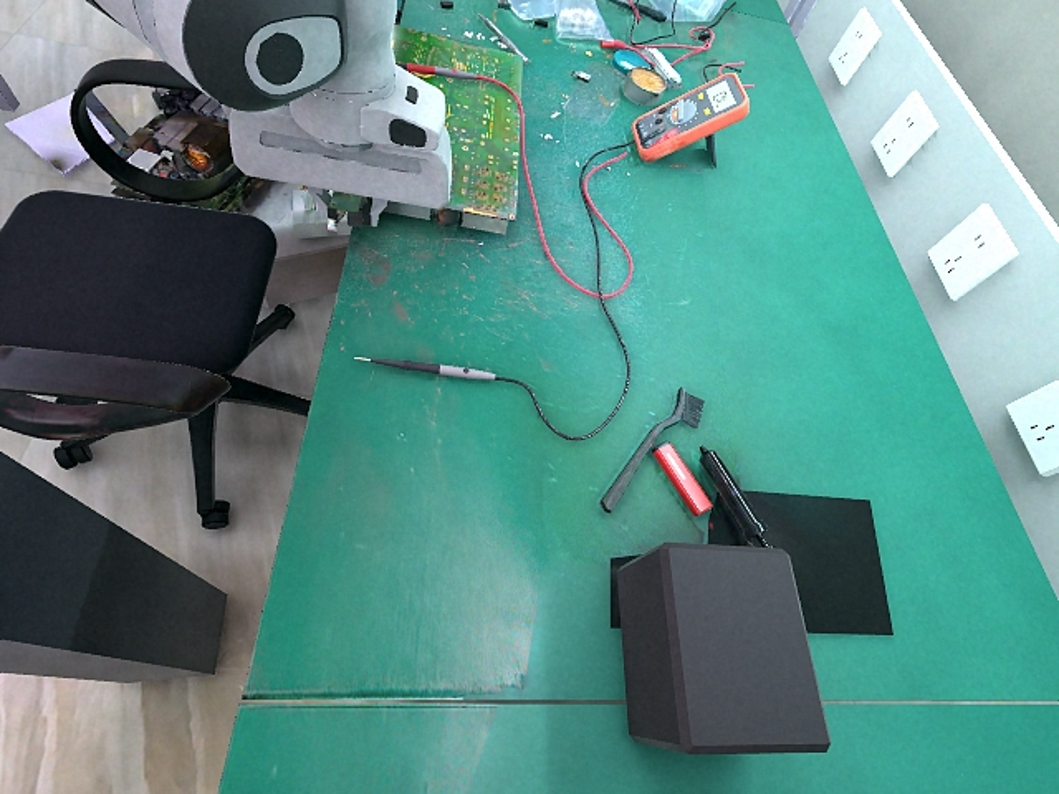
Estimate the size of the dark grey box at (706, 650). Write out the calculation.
Physical size ~ 13.1 cm
Opposite edges: (623, 656), (808, 643)
Size in pixels = sqrt((808 - 623)**2 + (656 - 643)**2) = 185 px
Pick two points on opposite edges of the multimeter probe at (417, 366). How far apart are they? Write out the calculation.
Physical size ~ 13.0 cm
Opposite edges: (359, 359), (494, 376)
Size in pixels = sqrt((494 - 359)**2 + (376 - 359)**2) = 136 px
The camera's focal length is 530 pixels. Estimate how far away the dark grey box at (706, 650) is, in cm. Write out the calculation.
Depth = focal length * physical size / size in pixels = 530 * 13.1 / 185 = 37.5 cm
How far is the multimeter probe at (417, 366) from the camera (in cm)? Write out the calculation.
Depth = focal length * physical size / size in pixels = 530 * 13.0 / 136 = 50.7 cm
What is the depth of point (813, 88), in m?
0.99
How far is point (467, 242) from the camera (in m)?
0.62
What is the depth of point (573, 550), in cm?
46.7
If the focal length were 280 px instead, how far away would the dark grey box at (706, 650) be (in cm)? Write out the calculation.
Depth = focal length * physical size / size in pixels = 280 * 13.1 / 185 = 19.8 cm
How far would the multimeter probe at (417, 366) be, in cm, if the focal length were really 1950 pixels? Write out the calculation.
Depth = focal length * physical size / size in pixels = 1950 * 13.0 / 136 = 186.4 cm
